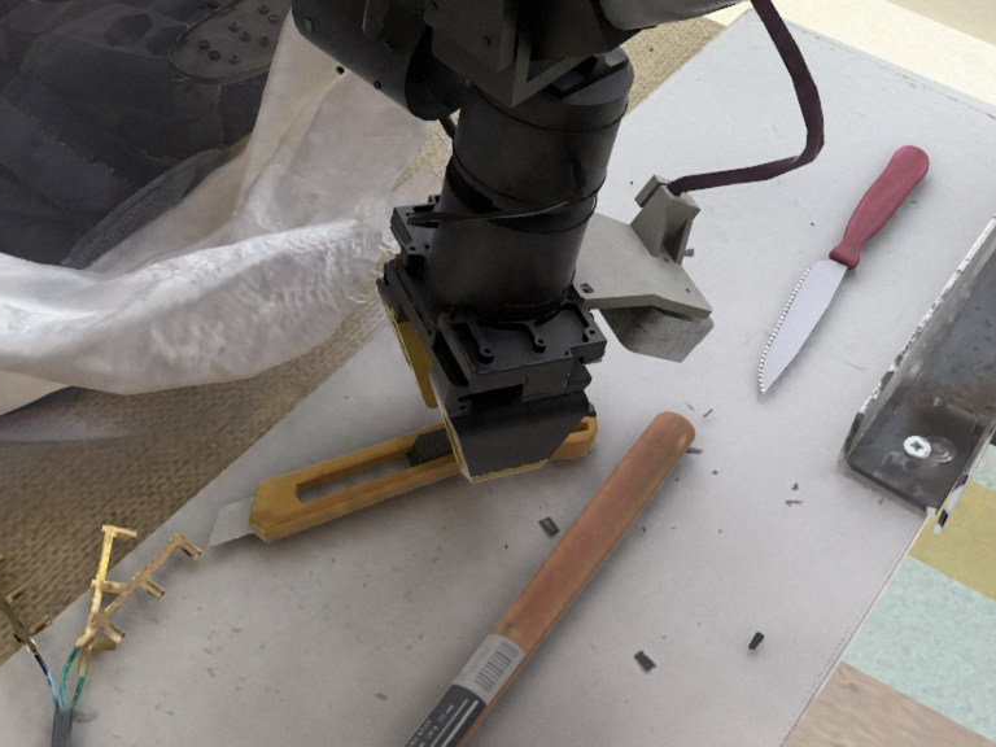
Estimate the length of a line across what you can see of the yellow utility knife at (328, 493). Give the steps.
True size ≈ 2.6 cm
Endpoints: (318, 463), (337, 517)
Size in pixels = √((337 − 318)² + (517 − 463)²) = 57 px
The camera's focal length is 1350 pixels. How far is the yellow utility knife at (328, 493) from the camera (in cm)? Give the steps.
Distance from the camera = focal length × true size ÷ size in pixels = 1350 × 2.6 ÷ 57 = 61.6 cm
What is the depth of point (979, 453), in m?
0.606
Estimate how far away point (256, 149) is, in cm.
66.0
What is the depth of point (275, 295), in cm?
58.0
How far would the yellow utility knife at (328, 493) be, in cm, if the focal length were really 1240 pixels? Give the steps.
Distance from the camera = focal length × true size ÷ size in pixels = 1240 × 2.6 ÷ 57 = 56.6 cm
